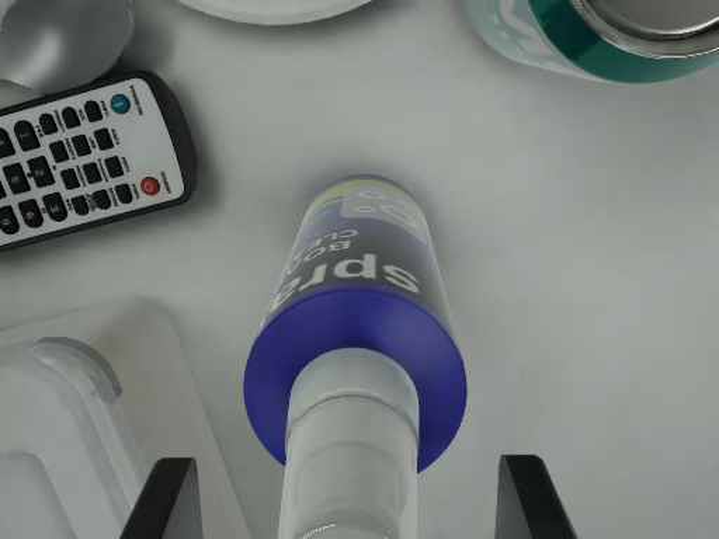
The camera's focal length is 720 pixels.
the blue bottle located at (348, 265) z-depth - 169 mm.
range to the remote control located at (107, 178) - 265 mm.
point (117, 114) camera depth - 257 mm.
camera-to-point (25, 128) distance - 258 mm.
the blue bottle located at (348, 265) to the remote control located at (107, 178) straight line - 136 mm.
